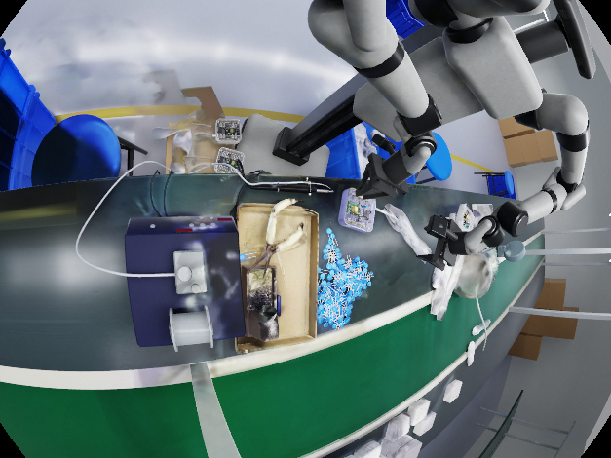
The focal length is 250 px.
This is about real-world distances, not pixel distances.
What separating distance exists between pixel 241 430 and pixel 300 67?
189.6 cm

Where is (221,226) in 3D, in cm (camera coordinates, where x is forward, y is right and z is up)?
(36.8, -13.0, 0.4)

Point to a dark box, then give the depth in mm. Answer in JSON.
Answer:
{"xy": [210, 273], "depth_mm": 343}

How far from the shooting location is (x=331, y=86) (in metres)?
1.566

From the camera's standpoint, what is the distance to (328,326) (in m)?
0.587

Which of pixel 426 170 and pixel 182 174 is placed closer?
pixel 182 174

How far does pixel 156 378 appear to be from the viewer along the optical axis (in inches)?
15.00

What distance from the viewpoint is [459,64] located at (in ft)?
0.913

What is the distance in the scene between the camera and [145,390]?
1.221 feet

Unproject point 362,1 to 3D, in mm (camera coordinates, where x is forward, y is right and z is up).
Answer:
(120, 41, 162)

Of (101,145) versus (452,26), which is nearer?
(452,26)

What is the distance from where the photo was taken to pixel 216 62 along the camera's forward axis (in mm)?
1176

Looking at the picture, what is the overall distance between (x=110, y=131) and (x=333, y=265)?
2.503 feet

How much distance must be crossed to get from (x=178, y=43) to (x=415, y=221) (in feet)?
5.244

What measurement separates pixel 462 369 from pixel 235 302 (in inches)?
50.83

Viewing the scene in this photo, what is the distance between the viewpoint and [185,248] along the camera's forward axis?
1.076ft

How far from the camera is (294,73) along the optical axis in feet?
4.677
